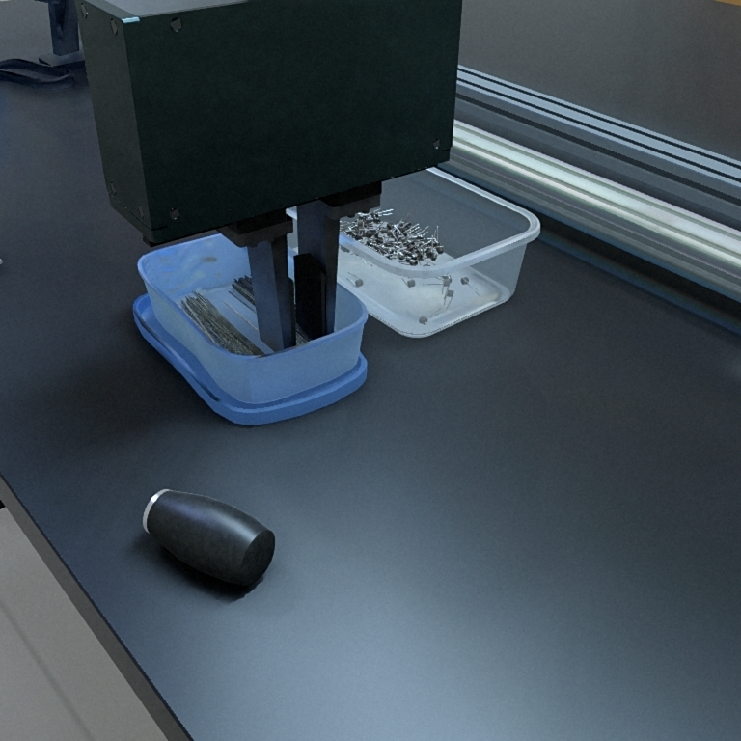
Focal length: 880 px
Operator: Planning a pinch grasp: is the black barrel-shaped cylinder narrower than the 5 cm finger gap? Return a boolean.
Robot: True
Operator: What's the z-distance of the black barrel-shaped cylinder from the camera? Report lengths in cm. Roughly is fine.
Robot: 32
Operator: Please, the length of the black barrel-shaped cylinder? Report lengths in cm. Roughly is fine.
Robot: 5
